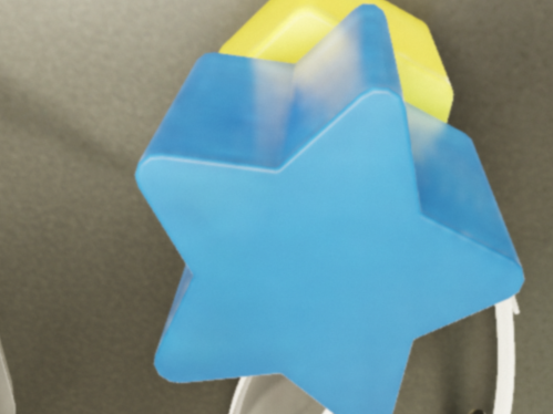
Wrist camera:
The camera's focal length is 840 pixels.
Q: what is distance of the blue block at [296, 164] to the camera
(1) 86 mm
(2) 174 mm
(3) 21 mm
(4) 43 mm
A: (1) 86 mm
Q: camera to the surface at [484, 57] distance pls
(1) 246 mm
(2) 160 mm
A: (2) 160 mm
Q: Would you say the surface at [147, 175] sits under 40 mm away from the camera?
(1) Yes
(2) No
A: (2) No
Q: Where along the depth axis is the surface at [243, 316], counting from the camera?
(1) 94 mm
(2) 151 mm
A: (1) 94 mm
